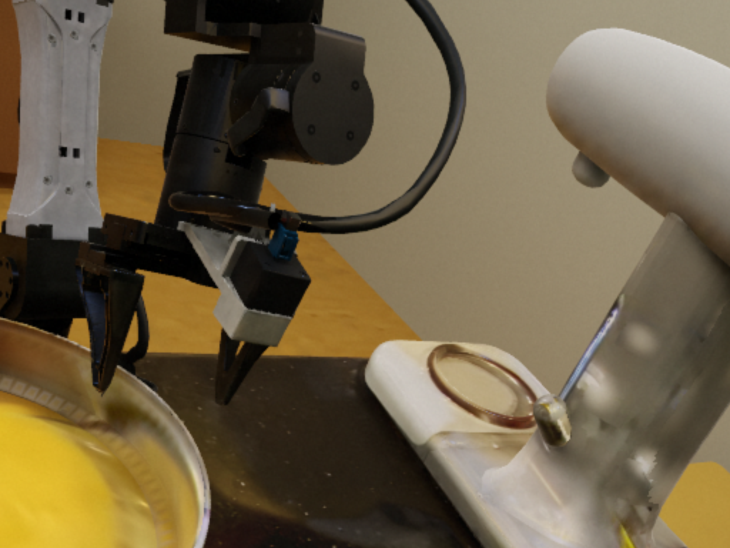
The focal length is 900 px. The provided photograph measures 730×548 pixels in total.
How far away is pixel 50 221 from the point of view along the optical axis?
28.16 inches

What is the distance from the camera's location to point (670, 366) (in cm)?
80.0

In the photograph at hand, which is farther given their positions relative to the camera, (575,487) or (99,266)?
(575,487)

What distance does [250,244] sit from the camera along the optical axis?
0.47m

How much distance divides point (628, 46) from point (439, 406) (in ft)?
1.35

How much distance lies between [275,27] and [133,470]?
316mm

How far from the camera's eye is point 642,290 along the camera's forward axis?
796 mm

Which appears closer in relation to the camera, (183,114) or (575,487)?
(183,114)

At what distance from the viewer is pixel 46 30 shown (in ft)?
2.31

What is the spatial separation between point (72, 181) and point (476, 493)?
46.8 cm

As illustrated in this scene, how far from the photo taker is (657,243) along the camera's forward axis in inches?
31.02

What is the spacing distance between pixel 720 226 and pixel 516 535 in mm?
339

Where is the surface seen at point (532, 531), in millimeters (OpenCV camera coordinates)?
(161, 247, 843)

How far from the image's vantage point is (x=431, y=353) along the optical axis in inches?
41.35

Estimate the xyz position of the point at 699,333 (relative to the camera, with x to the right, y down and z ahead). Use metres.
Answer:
(0.300, 0.053, 0.787)

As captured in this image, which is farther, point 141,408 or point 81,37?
point 81,37

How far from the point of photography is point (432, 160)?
0.50m
